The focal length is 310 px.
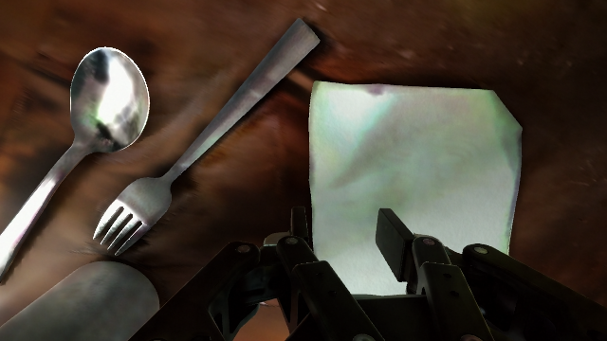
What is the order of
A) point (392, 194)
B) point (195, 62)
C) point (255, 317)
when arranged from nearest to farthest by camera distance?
1. point (195, 62)
2. point (392, 194)
3. point (255, 317)

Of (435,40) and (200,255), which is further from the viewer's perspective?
(200,255)

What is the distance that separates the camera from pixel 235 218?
21.2cm

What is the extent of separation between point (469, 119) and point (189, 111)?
179 millimetres

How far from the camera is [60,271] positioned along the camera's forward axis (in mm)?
215

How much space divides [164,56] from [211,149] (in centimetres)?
6.1

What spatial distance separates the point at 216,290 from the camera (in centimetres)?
9.3

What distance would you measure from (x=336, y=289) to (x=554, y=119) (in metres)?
0.210

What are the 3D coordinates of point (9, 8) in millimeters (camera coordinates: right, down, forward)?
(-165, -91, 175)

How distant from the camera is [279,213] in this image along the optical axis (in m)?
0.213

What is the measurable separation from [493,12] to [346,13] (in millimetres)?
90

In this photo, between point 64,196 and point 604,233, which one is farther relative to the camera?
point 604,233

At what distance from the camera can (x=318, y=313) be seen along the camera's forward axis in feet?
0.265

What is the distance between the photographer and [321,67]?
0.629 feet

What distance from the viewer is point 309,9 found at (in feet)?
0.602

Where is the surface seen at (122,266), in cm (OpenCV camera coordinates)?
(-12.2, 6.5, 21.0)

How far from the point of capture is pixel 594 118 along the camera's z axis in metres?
0.209
